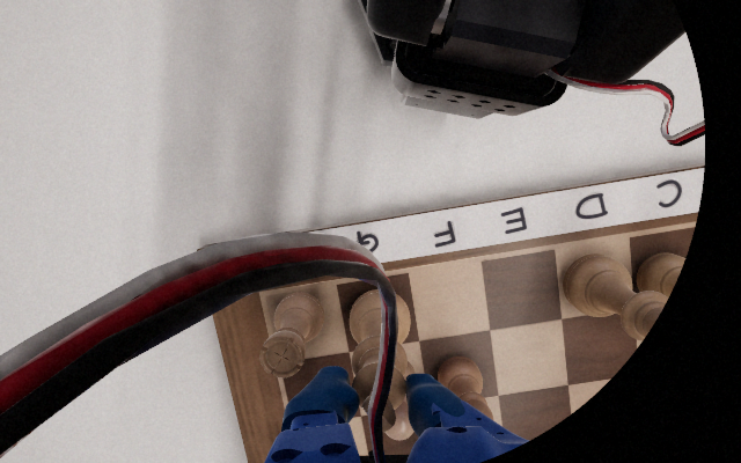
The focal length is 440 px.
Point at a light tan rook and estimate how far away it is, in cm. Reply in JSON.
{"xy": [286, 359], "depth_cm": 19.3}
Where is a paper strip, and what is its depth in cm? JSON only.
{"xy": [658, 190], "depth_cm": 23.1}
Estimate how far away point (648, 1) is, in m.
0.087
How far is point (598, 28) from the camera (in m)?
0.099
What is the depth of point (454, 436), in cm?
9.5
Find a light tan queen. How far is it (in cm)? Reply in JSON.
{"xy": [598, 276], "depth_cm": 22.2}
